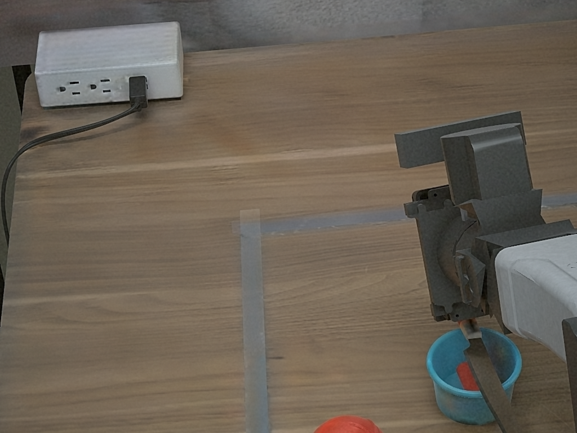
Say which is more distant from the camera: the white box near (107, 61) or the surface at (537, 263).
the white box near (107, 61)

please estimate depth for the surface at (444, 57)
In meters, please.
roughly 1.80 m

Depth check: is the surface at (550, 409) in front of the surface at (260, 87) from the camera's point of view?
yes

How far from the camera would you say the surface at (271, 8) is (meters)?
roughly 1.83 m

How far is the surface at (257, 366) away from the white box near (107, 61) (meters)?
roughly 0.40 m

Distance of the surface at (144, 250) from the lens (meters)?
roughly 1.61 m

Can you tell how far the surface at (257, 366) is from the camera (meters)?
roughly 1.50 m

